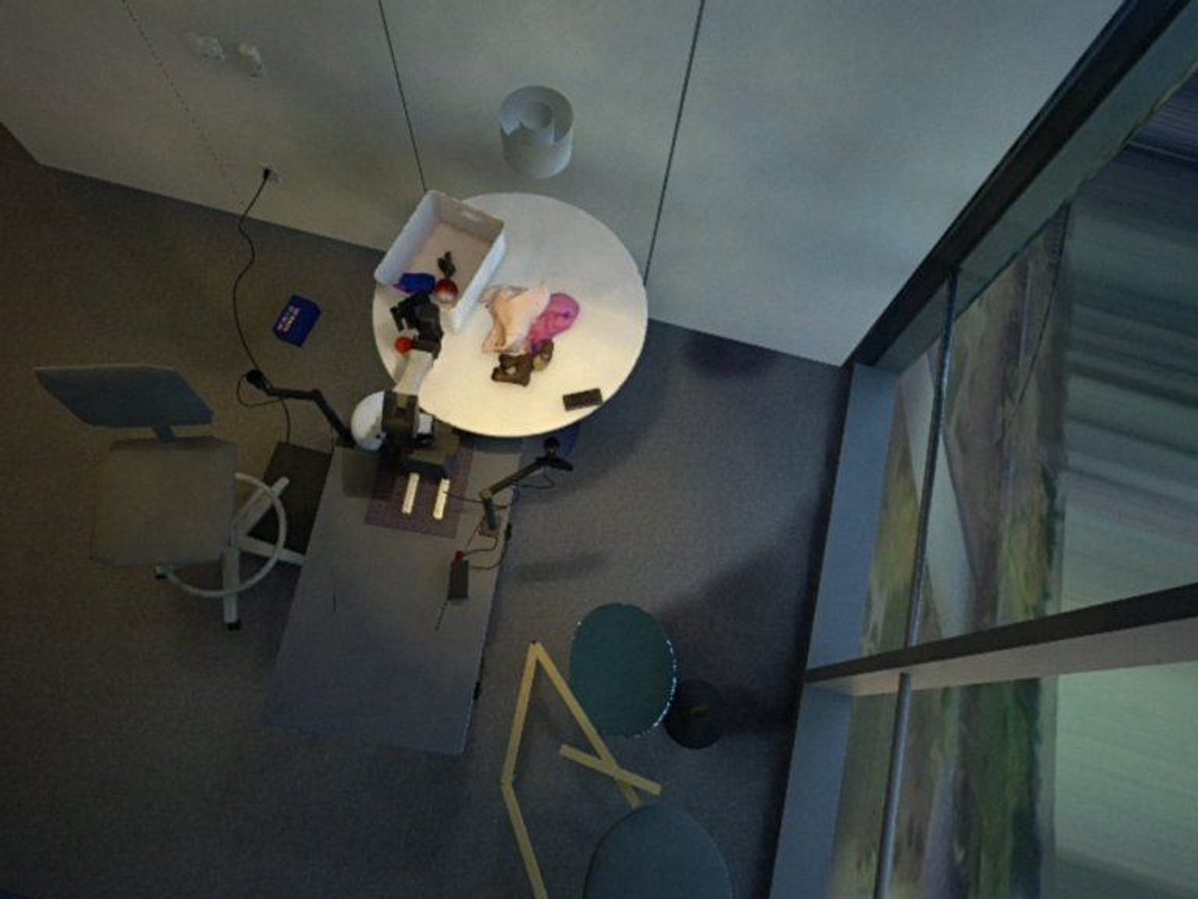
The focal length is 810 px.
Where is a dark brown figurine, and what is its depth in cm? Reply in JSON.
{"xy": [537, 361], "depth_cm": 260.3}
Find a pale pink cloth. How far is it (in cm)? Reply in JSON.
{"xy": [520, 311], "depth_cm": 261.4}
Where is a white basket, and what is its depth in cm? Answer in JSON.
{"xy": [460, 238], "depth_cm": 280.8}
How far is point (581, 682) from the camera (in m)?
2.914
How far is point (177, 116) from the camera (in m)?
3.393
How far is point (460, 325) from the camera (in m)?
2.696
